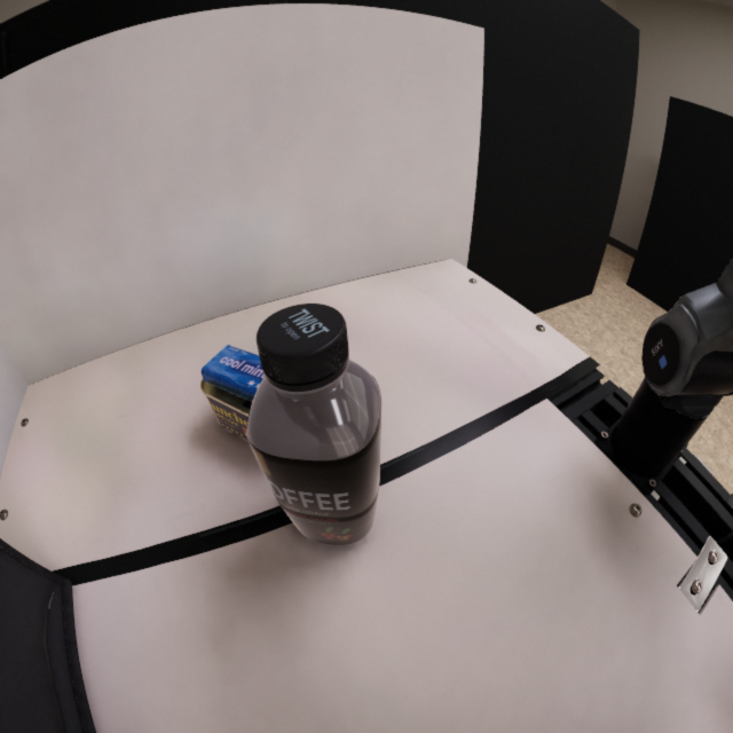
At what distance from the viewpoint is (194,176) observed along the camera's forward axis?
0.35 m

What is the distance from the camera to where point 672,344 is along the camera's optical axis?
0.20 meters

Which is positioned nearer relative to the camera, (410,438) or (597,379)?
(410,438)

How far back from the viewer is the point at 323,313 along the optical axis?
155 mm

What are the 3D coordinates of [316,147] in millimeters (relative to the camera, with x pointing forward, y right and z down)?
(388, -61, -270)

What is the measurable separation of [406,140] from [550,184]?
1.34 metres

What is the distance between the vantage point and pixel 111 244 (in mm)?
341

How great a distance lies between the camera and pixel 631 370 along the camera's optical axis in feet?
5.04

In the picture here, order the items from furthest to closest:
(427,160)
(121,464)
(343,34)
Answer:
(427,160), (343,34), (121,464)

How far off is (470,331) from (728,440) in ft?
6.07

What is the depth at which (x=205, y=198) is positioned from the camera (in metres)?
0.37

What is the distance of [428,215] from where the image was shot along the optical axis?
0.52m

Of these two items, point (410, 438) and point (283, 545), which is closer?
point (283, 545)

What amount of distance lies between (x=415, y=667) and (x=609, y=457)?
0.824ft

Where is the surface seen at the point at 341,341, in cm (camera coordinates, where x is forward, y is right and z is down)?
(14.5, -1.0, -1.0)

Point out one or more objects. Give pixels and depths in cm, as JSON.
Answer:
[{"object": "bottle", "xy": [293, 455], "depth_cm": 15.6}]

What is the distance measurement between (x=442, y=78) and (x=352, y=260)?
0.996 ft

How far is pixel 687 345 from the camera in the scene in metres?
0.18
